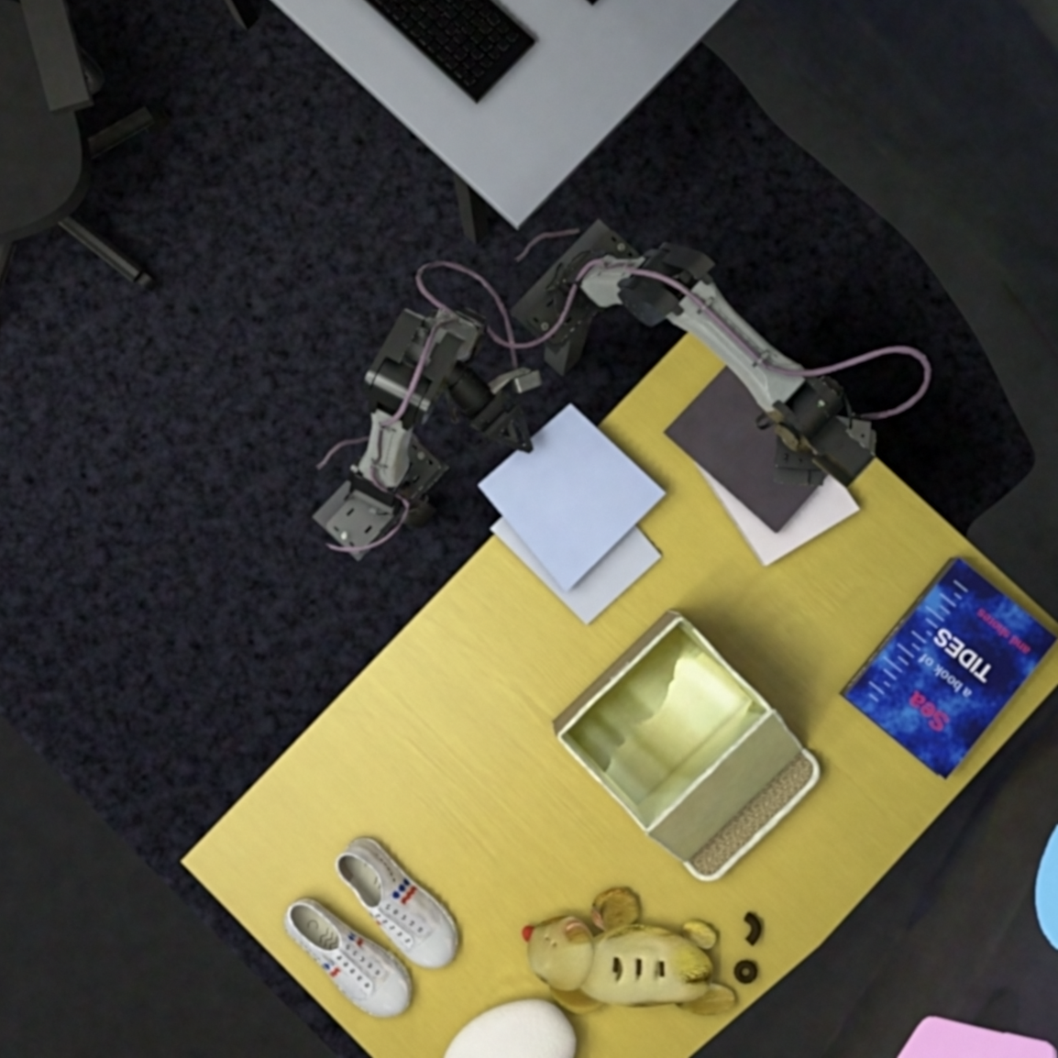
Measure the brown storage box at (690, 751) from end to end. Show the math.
Real span ≈ 36.0 cm
Edges: (608, 666), (767, 831)
Apparent span = √((767 - 608)² + (831 - 666)²) = 229 px
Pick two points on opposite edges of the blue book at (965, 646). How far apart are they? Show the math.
Real span ≈ 28.1 cm
Edges: (891, 737), (1006, 596)
Apparent span = √((1006 - 891)² + (737 - 596)²) = 182 px
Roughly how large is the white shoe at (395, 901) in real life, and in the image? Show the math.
Real span ≈ 23.7 cm
Edges: (344, 850), (451, 957)
Apparent span = √((451 - 344)² + (957 - 850)²) = 151 px
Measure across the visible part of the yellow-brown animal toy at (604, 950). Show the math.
Real span ≈ 26.7 cm
Edges: (527, 949), (703, 952)
Apparent span = √((703 - 527)² + (952 - 949)²) = 176 px
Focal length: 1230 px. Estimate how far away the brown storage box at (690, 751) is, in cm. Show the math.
Depth = focal length · real span / apparent span = 1230 · 36.0 / 229 = 193.4 cm
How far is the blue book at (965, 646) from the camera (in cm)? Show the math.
Depth = focal length · real span / apparent span = 1230 · 28.1 / 182 = 189.9 cm
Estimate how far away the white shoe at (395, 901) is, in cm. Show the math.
Depth = focal length · real span / apparent span = 1230 · 23.7 / 151 = 193.1 cm
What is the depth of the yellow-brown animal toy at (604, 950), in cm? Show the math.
Depth = focal length · real span / apparent span = 1230 · 26.7 / 176 = 186.6 cm
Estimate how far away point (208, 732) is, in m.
2.70
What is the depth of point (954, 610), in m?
1.89
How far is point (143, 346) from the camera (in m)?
2.77
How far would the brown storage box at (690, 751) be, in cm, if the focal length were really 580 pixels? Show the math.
Depth = focal length · real span / apparent span = 580 · 36.0 / 229 = 91.2 cm
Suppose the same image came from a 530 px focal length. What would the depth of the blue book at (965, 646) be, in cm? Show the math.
Depth = focal length · real span / apparent span = 530 · 28.1 / 182 = 81.8 cm
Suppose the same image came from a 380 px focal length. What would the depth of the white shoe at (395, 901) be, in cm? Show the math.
Depth = focal length · real span / apparent span = 380 · 23.7 / 151 = 59.6 cm
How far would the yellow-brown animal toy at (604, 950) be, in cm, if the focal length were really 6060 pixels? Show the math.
Depth = focal length · real span / apparent span = 6060 · 26.7 / 176 = 919.3 cm
